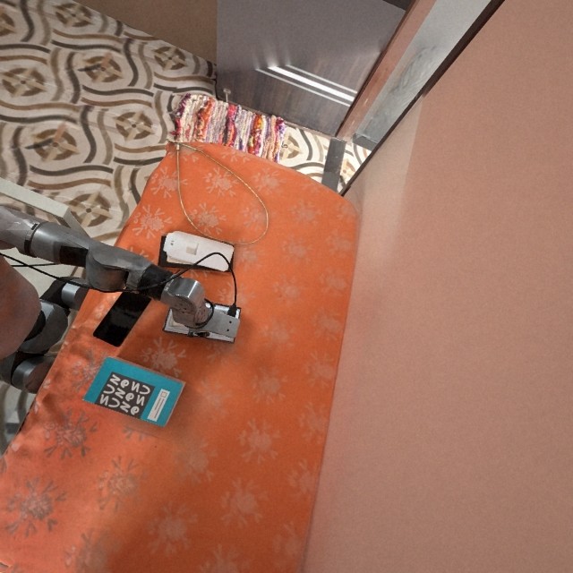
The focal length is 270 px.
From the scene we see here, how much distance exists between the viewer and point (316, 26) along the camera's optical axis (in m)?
1.415

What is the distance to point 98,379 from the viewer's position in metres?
0.617

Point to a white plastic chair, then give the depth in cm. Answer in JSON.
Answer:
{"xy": [61, 209], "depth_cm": 84.3}

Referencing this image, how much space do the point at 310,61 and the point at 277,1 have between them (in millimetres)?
316

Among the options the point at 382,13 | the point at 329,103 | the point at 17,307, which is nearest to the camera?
the point at 17,307

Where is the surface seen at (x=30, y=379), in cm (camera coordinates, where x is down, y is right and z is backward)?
(23.6, -65.1, -69.6)

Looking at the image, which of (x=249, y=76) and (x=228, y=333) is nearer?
(x=228, y=333)

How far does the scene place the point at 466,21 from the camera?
4.582ft

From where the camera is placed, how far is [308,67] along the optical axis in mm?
1611

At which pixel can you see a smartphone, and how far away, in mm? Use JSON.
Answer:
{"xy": [135, 307], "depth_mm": 722}

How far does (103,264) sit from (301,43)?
170.6 centimetres

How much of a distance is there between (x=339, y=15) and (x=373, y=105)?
0.646m

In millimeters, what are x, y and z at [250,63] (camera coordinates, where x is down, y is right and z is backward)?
(-1324, -215, -1619)

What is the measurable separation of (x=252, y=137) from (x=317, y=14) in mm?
722

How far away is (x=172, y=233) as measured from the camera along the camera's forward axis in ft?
2.569

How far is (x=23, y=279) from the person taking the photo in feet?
1.759

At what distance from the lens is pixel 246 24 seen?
1.437m

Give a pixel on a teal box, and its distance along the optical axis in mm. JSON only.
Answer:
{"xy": [132, 384], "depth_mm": 632}

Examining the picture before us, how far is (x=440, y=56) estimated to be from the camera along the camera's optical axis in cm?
156.1

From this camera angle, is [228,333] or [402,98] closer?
[228,333]
